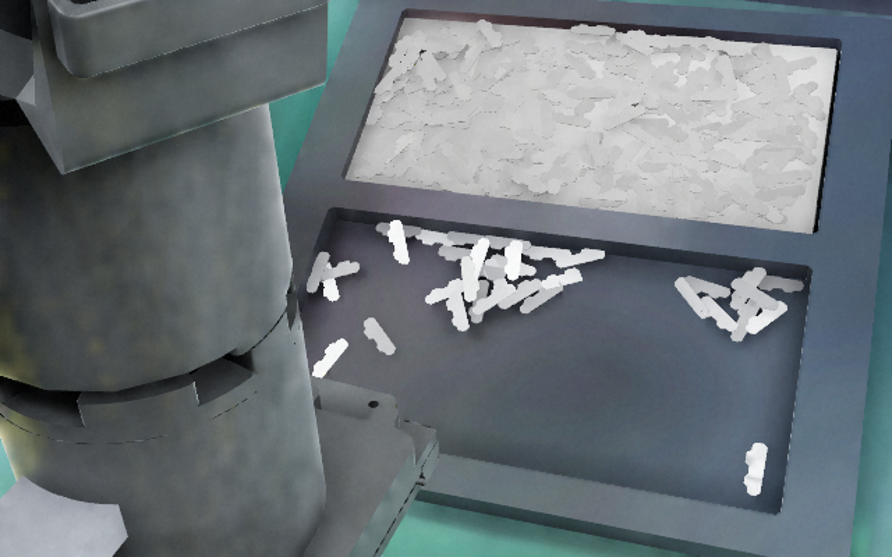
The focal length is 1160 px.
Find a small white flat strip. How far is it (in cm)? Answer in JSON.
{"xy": [400, 241], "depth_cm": 40.4}
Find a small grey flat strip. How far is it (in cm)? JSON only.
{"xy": [383, 339], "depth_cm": 38.7}
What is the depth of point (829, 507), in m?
0.323
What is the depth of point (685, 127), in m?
0.404
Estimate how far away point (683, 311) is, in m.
0.373
